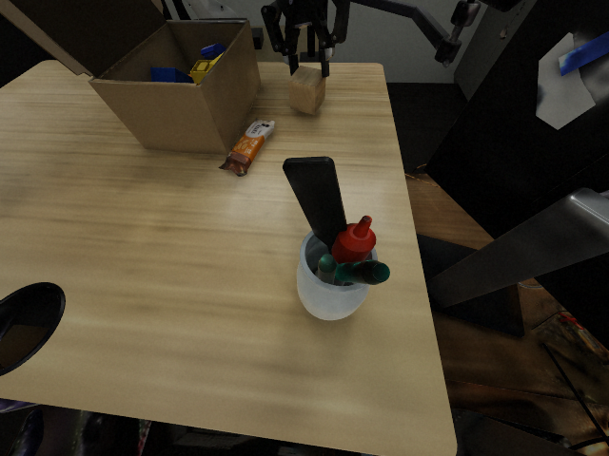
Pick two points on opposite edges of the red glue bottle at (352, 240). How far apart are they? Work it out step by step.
Actual size ≈ 3.0 cm
Opposite edges: (333, 245), (375, 235)
Size in pixels = √((375 − 333)² + (245 − 235)²) = 43 px
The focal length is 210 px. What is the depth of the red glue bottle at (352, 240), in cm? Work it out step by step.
Depth = focal length × actual size / size in pixels = 210 × 3.0 / 43 = 14.7 cm
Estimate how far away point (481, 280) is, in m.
0.374
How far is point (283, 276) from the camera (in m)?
0.247
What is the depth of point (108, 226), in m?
0.291
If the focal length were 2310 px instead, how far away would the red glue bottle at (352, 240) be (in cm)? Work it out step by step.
Depth = focal length × actual size / size in pixels = 2310 × 3.0 / 43 = 161.2 cm
